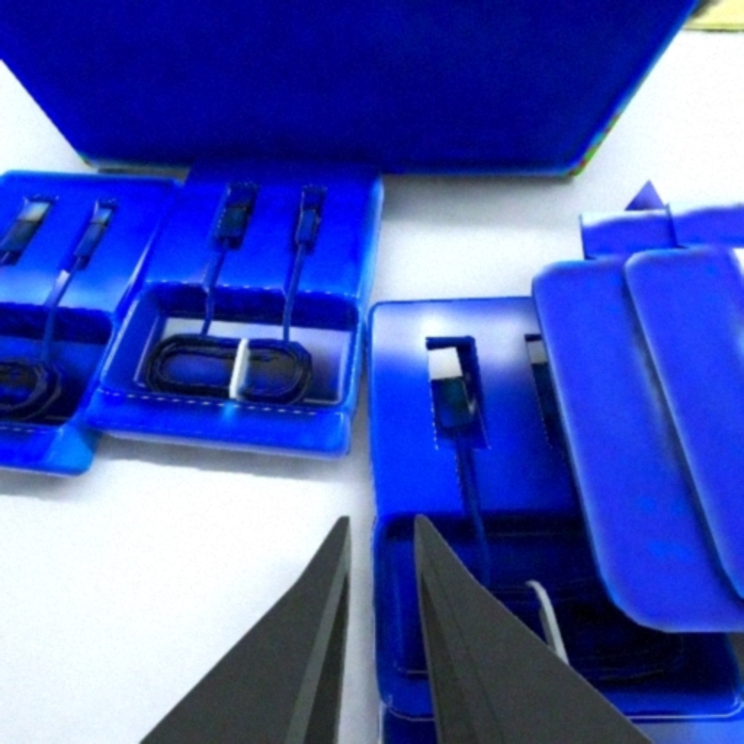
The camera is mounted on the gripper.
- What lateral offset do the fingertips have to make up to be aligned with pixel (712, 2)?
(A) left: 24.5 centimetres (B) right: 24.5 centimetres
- (B) right: 24.5 centimetres
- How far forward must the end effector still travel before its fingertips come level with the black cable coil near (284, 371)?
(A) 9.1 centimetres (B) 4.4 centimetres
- (B) 4.4 centimetres
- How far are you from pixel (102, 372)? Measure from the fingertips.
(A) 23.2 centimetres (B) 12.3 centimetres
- (B) 12.3 centimetres
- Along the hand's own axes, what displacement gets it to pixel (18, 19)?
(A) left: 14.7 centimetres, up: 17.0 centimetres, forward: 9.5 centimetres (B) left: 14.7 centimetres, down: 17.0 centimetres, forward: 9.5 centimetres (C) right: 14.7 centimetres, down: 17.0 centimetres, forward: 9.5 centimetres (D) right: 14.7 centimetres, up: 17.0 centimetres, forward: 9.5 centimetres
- (A) left: 14.7 centimetres, up: 17.0 centimetres, forward: 9.5 centimetres
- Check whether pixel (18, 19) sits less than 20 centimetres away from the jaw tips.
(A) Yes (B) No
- (B) No
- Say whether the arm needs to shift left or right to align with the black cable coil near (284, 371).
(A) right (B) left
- (B) left
